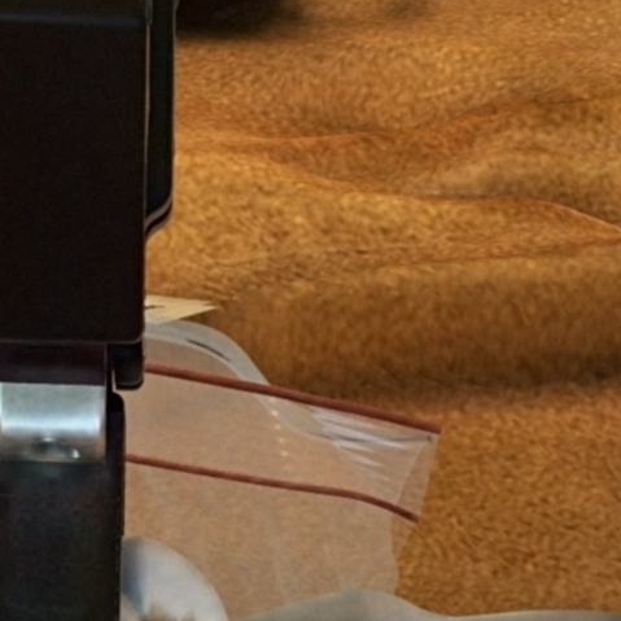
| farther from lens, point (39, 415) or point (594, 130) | Point (594, 130) |
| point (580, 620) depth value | 64.1 centimeters |
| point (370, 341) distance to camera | 97.3 centimeters |
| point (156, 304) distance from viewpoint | 97.4 centimeters |
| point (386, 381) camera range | 97.5 centimeters |
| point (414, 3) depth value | 119.3 centimeters |
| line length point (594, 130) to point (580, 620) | 44.5 centimeters |
